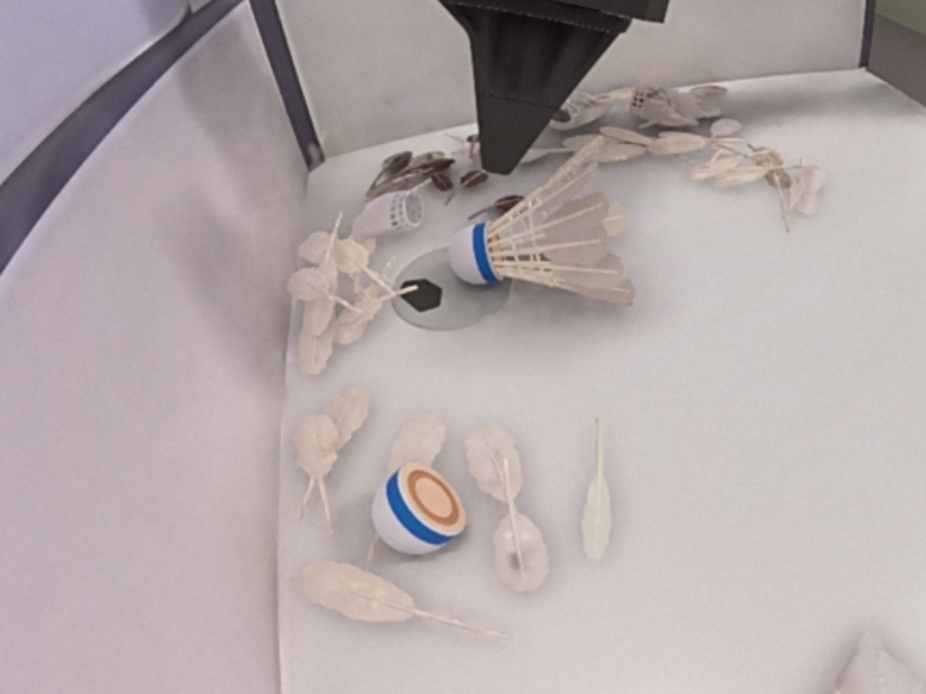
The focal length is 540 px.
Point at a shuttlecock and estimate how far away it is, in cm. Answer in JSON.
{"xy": [589, 218], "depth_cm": 19.7}
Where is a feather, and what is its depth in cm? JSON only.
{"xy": [597, 514], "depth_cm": 15.6}
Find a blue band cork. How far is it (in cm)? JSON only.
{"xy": [406, 514], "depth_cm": 14.1}
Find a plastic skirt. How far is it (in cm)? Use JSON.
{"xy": [655, 105], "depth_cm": 32.4}
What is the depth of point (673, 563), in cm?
14.4
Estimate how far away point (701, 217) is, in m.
0.264
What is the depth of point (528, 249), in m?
0.217
